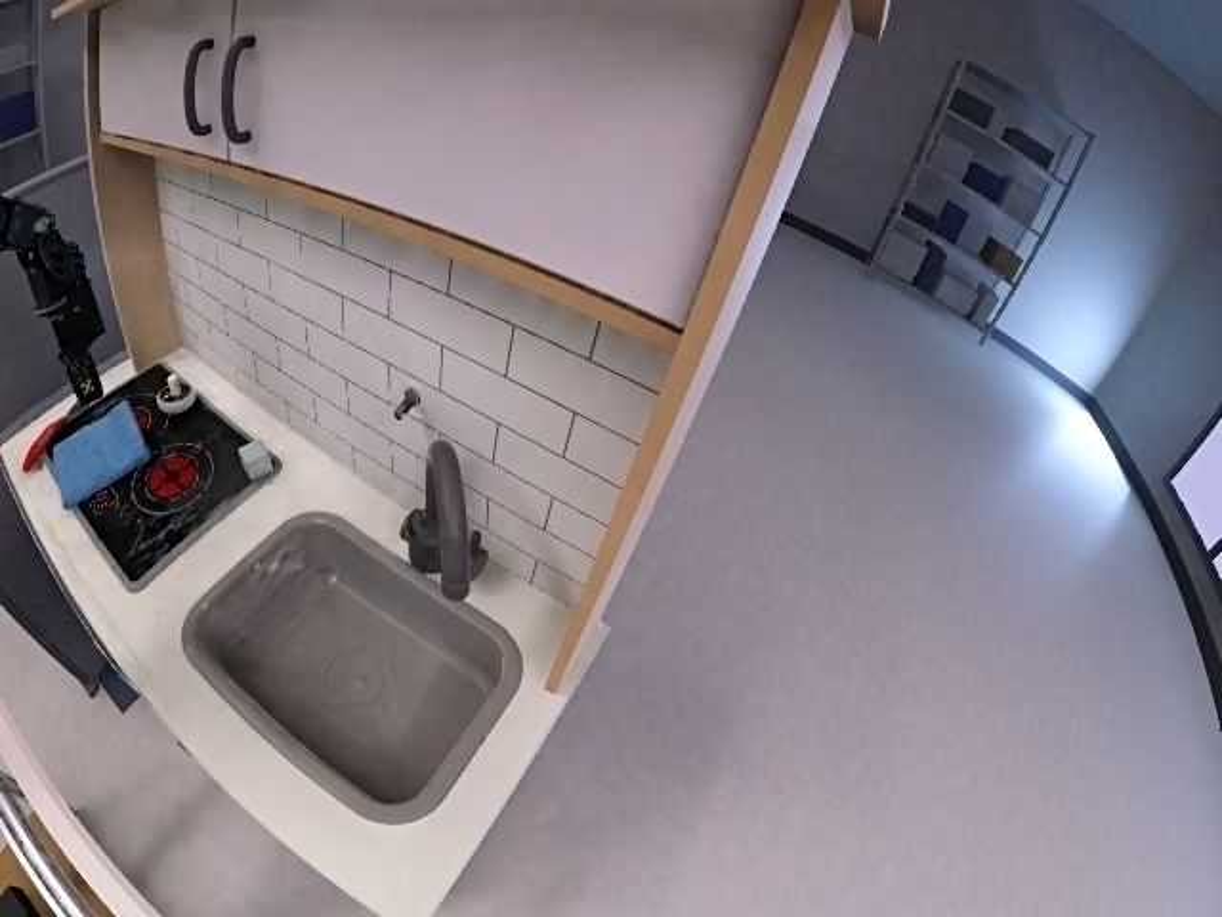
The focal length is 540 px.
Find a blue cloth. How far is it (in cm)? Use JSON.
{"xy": [119, 432], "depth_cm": 39.8}
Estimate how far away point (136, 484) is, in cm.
37.6
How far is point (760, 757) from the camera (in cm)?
88.3
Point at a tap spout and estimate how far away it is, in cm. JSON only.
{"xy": [440, 465], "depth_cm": 30.9}
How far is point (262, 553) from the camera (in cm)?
38.0
